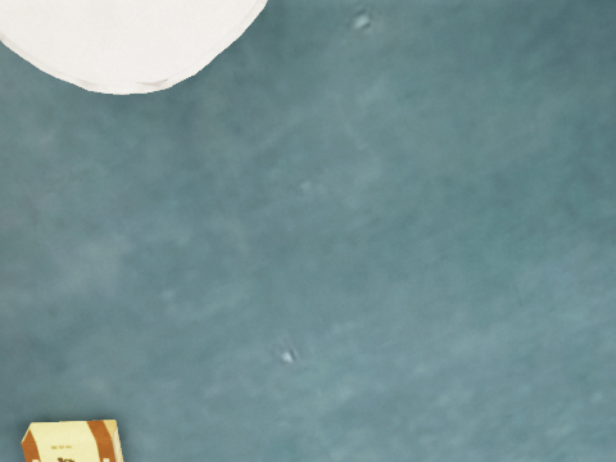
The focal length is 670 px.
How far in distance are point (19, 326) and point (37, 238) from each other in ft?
0.22

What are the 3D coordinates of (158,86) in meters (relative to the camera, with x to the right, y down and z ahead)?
(-0.062, -0.060, 0.274)

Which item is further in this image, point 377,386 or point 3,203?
point 377,386

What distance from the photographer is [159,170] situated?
1.291 ft

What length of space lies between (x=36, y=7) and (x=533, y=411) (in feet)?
1.32

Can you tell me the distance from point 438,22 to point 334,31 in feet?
0.18

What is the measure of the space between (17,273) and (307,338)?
0.19m

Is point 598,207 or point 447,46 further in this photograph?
point 598,207

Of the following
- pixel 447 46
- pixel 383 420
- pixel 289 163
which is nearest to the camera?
pixel 447 46

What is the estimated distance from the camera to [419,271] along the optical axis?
0.43 metres

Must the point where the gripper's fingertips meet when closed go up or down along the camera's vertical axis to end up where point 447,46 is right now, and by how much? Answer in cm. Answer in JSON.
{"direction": "up", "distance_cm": 12.2}

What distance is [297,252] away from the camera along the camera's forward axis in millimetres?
418

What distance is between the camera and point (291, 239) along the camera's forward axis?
0.41m

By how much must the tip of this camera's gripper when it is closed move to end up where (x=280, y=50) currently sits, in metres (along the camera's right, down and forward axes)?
(-0.017, -0.120, 0.290)

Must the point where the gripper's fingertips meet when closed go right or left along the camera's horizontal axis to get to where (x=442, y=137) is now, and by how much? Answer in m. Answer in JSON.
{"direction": "right", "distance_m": 0.076}

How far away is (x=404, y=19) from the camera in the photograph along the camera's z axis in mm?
364

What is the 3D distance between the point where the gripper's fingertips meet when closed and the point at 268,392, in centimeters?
39.4

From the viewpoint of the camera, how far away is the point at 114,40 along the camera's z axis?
0.27 metres

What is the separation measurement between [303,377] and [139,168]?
0.18 m

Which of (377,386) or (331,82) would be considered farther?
(377,386)

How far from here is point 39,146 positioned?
15.18 inches

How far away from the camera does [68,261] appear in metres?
0.42

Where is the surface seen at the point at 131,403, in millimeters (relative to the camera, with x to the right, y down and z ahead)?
(-124, 121, 461)

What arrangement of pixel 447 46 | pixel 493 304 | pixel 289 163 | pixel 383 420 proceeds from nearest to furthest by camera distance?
1. pixel 447 46
2. pixel 289 163
3. pixel 493 304
4. pixel 383 420

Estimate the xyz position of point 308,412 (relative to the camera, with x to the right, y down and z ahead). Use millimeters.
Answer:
(0, 127, 468)

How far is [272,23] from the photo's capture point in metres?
0.36

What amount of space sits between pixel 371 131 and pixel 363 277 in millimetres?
95
